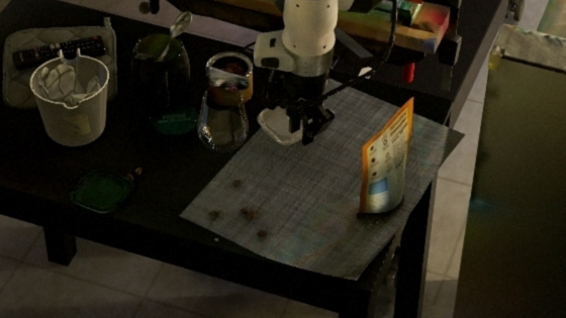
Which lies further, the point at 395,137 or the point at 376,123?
the point at 376,123

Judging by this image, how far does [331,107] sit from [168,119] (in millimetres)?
299

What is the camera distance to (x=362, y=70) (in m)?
3.524

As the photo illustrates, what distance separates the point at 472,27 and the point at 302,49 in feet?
4.670

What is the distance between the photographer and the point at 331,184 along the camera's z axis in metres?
2.476

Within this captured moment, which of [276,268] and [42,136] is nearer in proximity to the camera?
[276,268]

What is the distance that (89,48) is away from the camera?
267.1 cm

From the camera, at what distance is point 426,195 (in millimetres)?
2744

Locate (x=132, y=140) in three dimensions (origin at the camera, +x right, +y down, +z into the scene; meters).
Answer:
(-0.268, -0.032, 2.551)

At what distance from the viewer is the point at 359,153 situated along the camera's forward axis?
8.307 feet

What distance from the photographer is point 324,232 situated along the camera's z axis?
94.21 inches

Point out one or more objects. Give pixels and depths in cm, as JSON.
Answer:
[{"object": "clear stemless glass", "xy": [217, 133], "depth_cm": 247.7}, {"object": "green square container lid", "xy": [101, 199], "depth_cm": 244.2}, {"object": "translucent plastic pitcher", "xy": [66, 130], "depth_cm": 249.4}]

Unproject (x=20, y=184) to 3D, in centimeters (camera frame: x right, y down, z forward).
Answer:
(-45.2, 4.4, 247.0)

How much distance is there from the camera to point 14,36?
272.5cm

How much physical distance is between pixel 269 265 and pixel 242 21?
0.760 meters

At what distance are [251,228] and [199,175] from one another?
158 millimetres

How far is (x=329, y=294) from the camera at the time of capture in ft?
7.761
